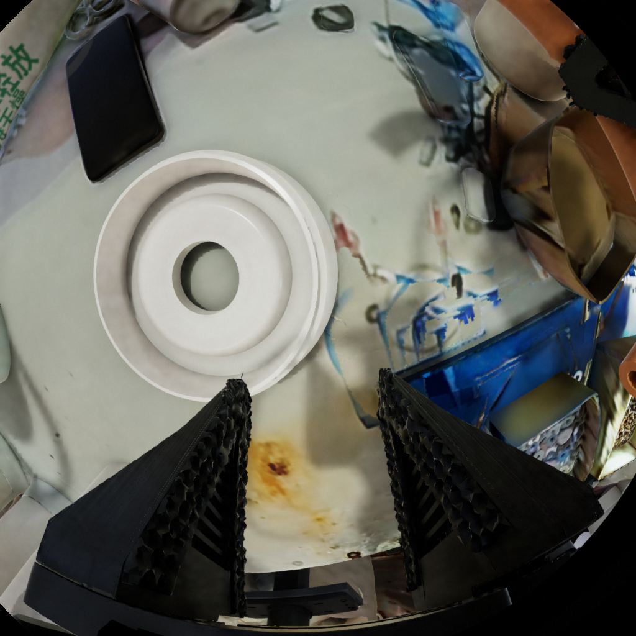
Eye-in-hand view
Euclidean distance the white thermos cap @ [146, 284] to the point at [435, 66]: 251 millimeters
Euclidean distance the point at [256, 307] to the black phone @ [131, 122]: 176 millimeters
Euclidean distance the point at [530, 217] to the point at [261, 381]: 200 millimeters
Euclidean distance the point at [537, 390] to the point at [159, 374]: 288 millimeters
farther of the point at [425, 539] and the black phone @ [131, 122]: the black phone @ [131, 122]
